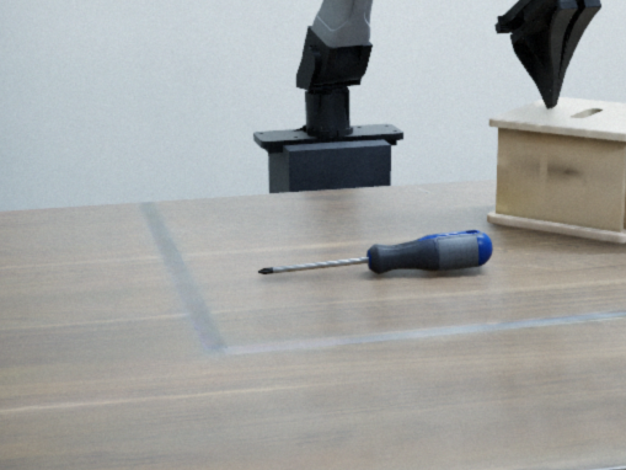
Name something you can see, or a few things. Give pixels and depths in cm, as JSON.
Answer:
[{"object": "wooden box", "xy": [554, 187], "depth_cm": 131.5}]

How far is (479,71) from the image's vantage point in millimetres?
2463

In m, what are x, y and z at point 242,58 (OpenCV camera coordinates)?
(-0.127, -0.319, 2.350)

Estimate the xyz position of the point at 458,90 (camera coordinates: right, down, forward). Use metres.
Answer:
(0.273, -0.272, 2.463)

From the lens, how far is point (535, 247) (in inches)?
50.21

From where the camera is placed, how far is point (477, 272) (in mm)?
1202

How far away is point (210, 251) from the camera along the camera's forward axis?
127.2 cm

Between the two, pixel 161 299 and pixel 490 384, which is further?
pixel 161 299

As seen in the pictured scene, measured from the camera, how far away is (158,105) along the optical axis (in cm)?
233.6

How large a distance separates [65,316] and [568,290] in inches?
17.19

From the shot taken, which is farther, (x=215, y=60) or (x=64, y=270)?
(x=215, y=60)

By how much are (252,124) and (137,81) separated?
0.747ft

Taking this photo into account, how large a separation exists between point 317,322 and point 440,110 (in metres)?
1.445

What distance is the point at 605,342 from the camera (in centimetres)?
102.7

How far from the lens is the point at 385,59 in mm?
2414

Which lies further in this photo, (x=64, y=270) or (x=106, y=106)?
(x=106, y=106)

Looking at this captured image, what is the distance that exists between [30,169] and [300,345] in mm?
1396

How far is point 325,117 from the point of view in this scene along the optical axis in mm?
1759
